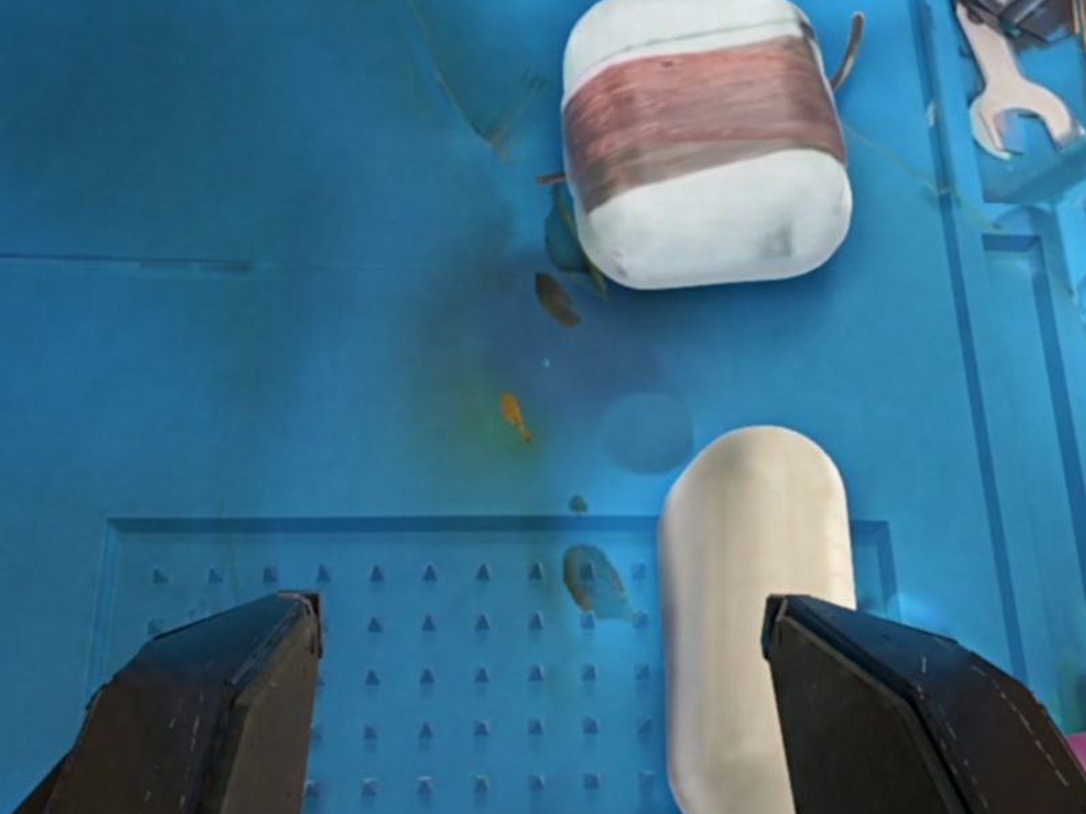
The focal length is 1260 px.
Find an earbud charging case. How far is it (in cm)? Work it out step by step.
Position in the image: (665, 98)
Edges: (562, 131), (845, 149)
Span in the image = √((845 - 562)² + (149 - 131)²) = 284 px
True span ≈ 4.6 cm
Distance = focal length · true span / span in the image = 1260 · 4.6 / 284 = 20.4 cm
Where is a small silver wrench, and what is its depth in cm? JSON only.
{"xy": [982, 30], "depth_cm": 23.9}
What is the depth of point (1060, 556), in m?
0.199
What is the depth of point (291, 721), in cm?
8.6
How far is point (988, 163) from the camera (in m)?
0.228
